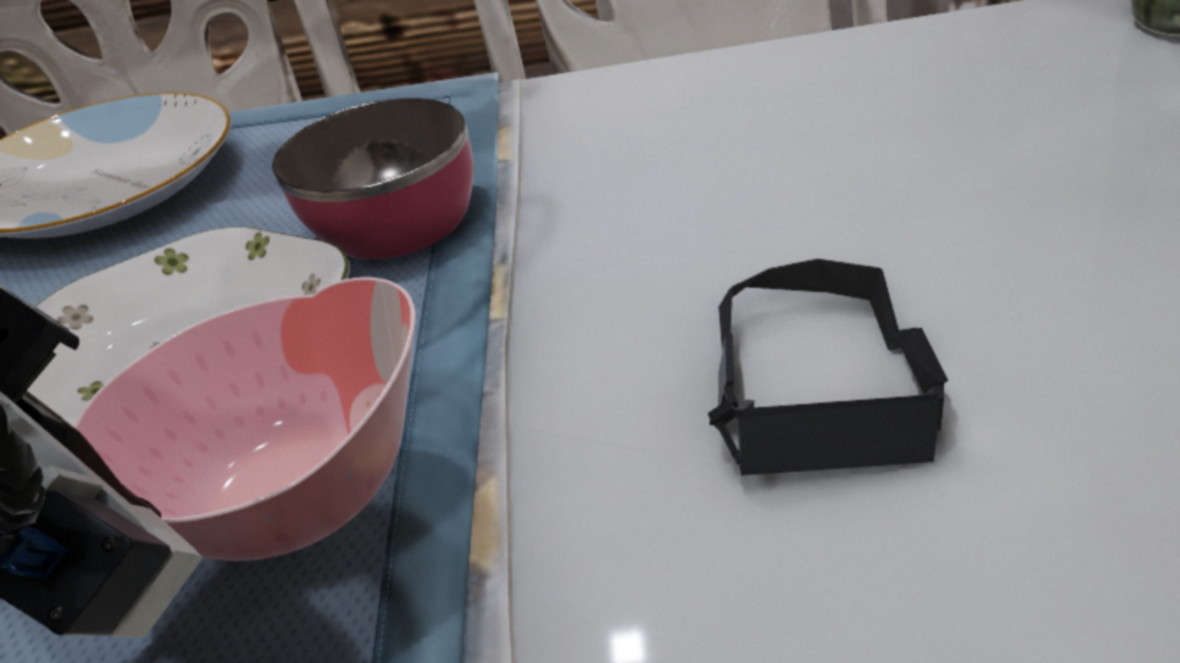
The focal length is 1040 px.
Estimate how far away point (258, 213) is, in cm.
72.6
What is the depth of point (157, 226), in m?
0.726
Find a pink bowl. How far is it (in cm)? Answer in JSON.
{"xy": [278, 443], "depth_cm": 48.4}
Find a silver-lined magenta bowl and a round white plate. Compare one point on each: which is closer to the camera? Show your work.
Silver-lined magenta bowl: at (370, 157), depth ≈ 70.7 cm
Round white plate: at (98, 154), depth ≈ 81.3 cm
Comparison: 70.7 < 81.3
Closer to the camera: silver-lined magenta bowl
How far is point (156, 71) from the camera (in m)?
0.947
